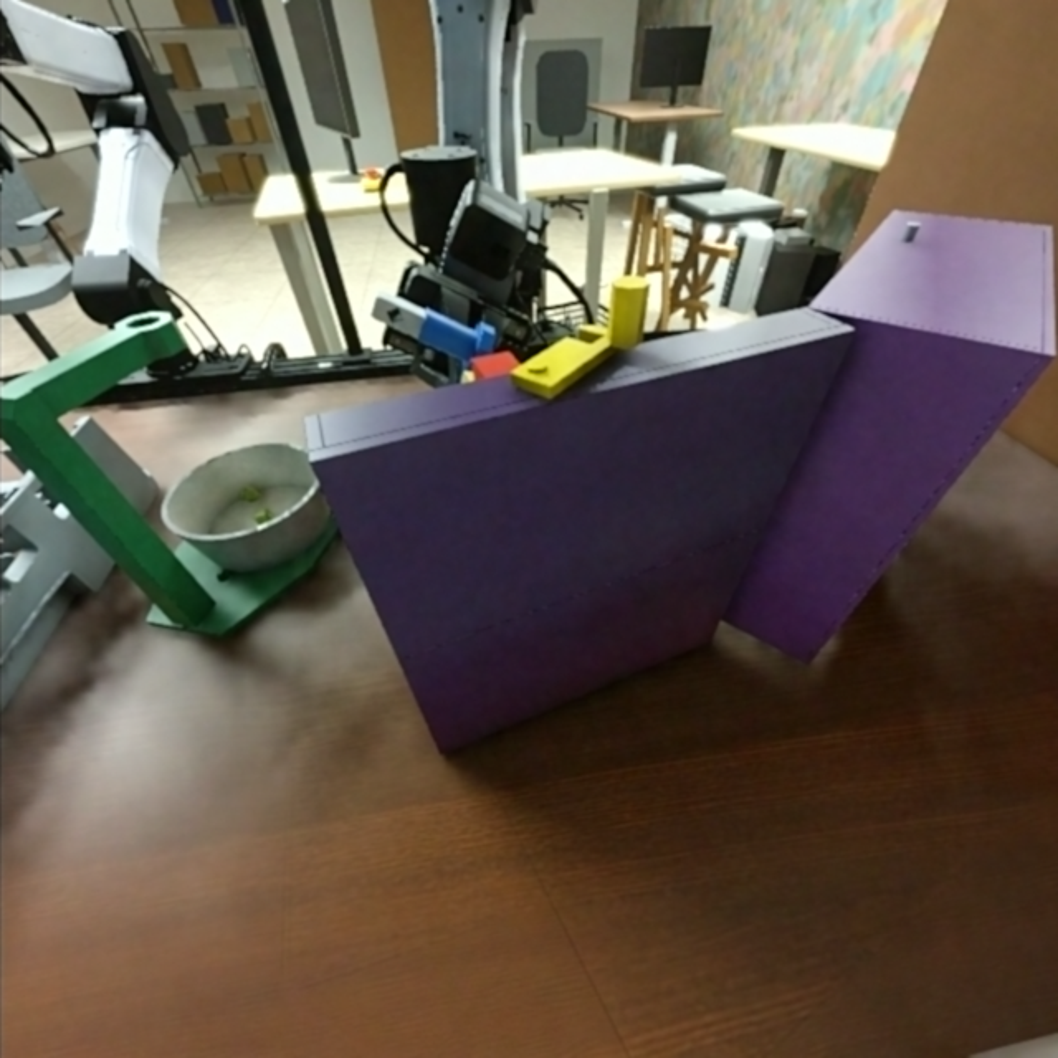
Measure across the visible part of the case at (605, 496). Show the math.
True size ≈ 28.1 cm
Edges: (352, 559), (1024, 393)
Apparent size = √((1024 − 352)² + (559 − 393)²) = 692 px
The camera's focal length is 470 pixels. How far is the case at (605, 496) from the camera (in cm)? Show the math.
Depth = focal length × true size ÷ apparent size = 470 × 28.1 ÷ 692 = 19.1 cm
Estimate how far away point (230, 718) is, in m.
0.34
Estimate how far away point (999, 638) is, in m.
0.37
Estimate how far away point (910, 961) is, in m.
0.24
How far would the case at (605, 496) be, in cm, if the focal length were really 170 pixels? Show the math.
Depth = focal length × true size ÷ apparent size = 170 × 28.1 ÷ 692 = 6.9 cm
